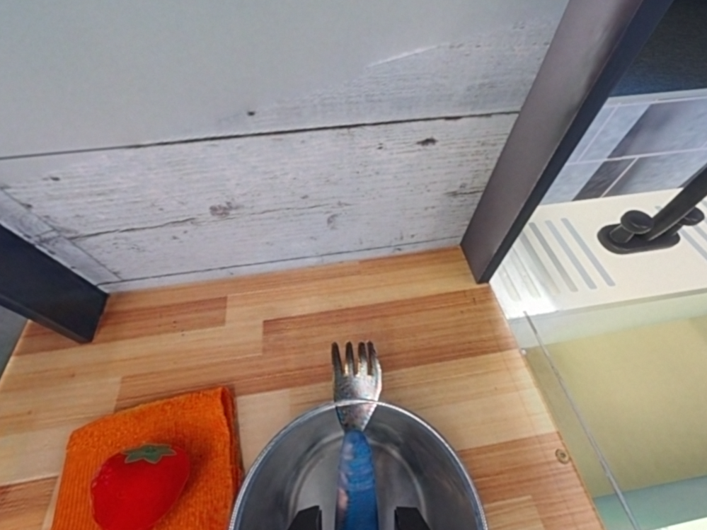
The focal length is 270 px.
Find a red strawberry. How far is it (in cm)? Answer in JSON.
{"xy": [141, 477], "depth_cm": 13.4}
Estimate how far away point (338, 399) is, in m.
0.150
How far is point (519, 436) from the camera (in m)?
0.183
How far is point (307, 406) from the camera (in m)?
0.193
